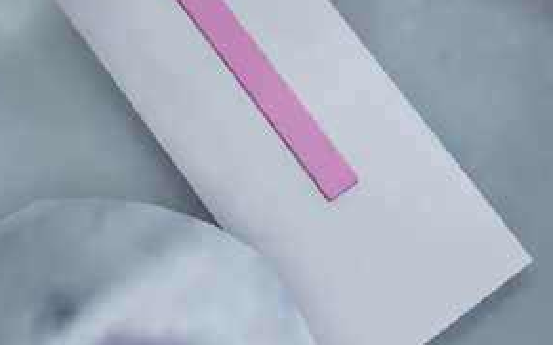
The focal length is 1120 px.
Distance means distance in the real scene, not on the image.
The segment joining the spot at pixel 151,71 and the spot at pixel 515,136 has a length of five centimetres.
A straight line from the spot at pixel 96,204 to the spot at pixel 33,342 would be two centimetres long.
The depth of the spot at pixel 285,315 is fourteen centimetres.
